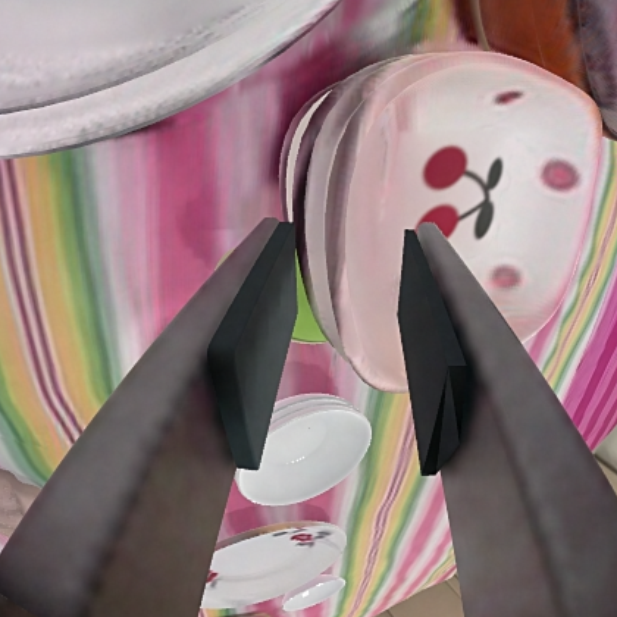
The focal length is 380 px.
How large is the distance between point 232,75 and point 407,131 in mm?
57

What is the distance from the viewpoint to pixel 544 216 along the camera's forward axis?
0.441 feet

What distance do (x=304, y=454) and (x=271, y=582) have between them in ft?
0.670

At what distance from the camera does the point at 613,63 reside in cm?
8.1

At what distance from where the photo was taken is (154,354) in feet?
0.122

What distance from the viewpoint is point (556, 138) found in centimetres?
11.6

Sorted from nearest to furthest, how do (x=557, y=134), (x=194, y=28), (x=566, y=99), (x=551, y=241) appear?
(x=194, y=28), (x=566, y=99), (x=557, y=134), (x=551, y=241)

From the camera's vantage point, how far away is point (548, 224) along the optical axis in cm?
13.4

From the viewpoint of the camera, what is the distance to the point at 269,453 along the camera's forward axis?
20.4cm

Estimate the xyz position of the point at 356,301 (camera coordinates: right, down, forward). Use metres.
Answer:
(0.014, -0.002, 0.113)

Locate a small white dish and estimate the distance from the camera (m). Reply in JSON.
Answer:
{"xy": [296, 470], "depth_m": 0.217}

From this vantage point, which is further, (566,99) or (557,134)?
(557,134)

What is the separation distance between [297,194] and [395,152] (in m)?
0.039

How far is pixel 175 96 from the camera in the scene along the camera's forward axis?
0.074m

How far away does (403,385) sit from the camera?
0.372 feet

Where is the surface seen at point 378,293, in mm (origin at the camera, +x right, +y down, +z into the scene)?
(23, -5, 124)

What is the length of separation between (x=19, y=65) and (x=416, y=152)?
0.111 meters
